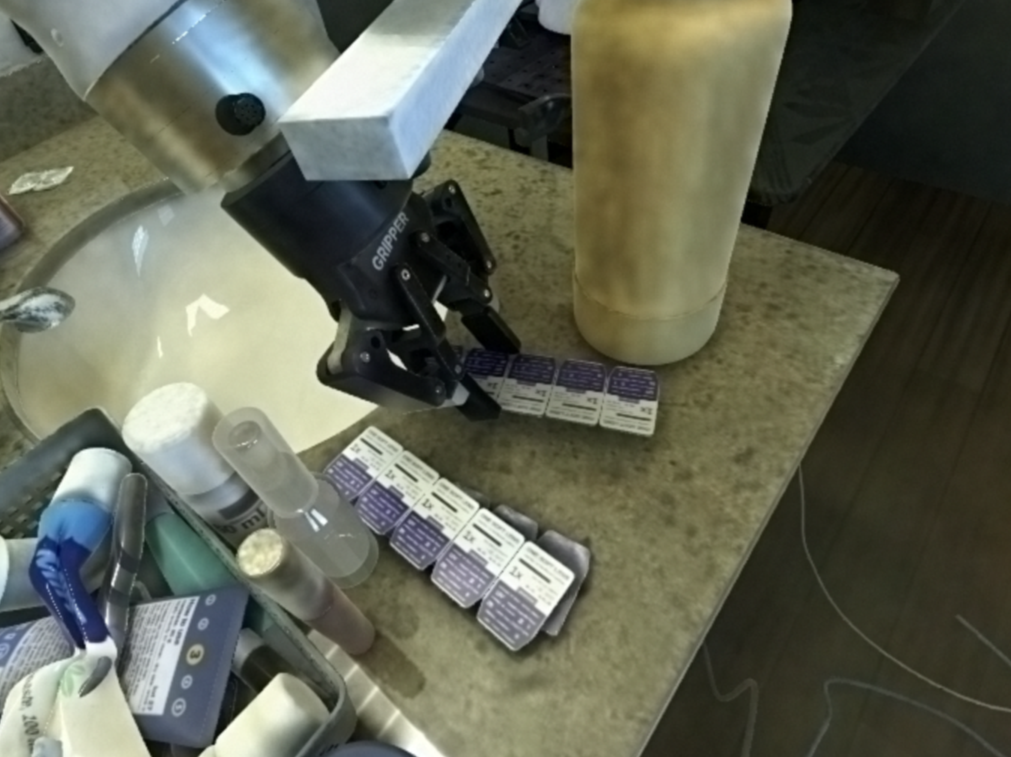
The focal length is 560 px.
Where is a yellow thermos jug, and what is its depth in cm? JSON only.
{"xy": [643, 101], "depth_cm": 23.2}
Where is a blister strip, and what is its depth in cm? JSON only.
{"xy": [580, 388], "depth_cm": 32.3}
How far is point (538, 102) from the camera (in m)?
0.519
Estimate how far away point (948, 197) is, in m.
1.624
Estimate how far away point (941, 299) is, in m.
1.389
